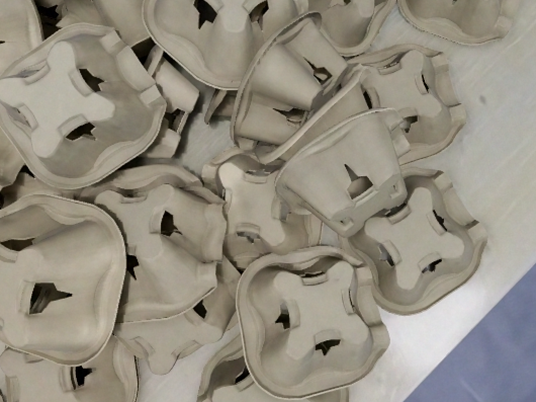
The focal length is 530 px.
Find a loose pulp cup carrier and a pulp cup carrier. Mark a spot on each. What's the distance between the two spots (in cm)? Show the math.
Loose pulp cup carrier: at (363, 339), depth ≈ 37.3 cm
Pulp cup carrier: at (40, 79), depth ≈ 34.9 cm
Gap in the image plane ≈ 27.8 cm
Depth gap = 37.3 - 34.9 = 2.4 cm
Total distance = √(gap in the image plane² + depth gap²) = √(27.8² + 2.4²) = 27.9 cm
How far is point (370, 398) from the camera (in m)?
0.430
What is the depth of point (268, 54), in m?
0.368
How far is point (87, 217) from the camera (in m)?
0.358
